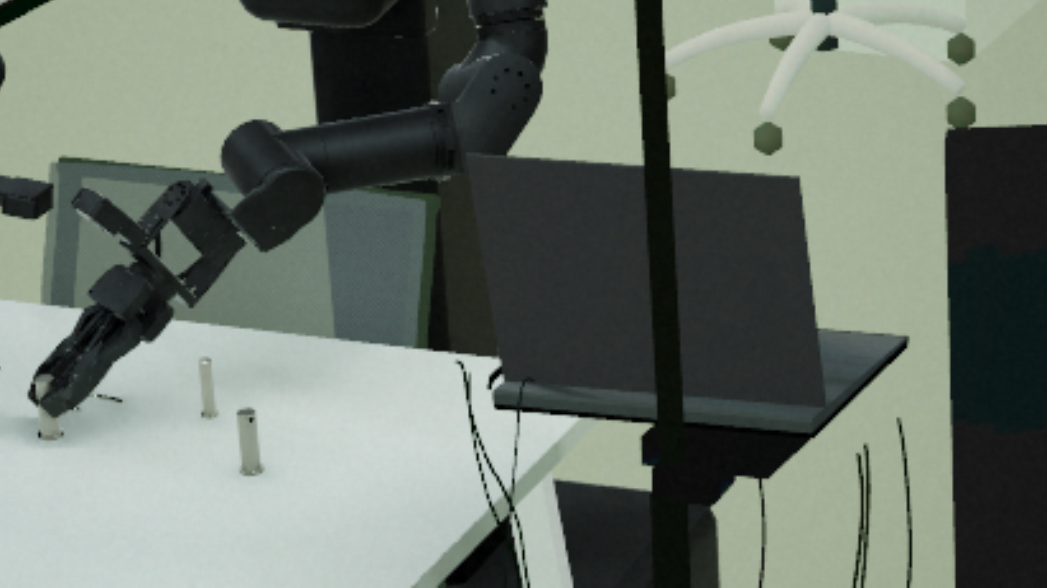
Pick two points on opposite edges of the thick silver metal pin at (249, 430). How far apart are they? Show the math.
Actual span ≈ 7.0 cm
Endpoints: (248, 407), (252, 475)
Apparent span = √((252 - 248)² + (475 - 407)²) = 68 px
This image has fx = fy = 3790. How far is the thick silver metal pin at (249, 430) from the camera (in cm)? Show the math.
Distance from the camera = focal length × actual span / apparent span = 3790 × 7.0 / 68 = 390.1 cm
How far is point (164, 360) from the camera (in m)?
4.066
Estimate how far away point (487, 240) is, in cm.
342.0
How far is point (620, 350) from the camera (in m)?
3.432
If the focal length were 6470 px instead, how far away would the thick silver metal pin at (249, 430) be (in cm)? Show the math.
Distance from the camera = focal length × actual span / apparent span = 6470 × 7.0 / 68 = 666.0 cm
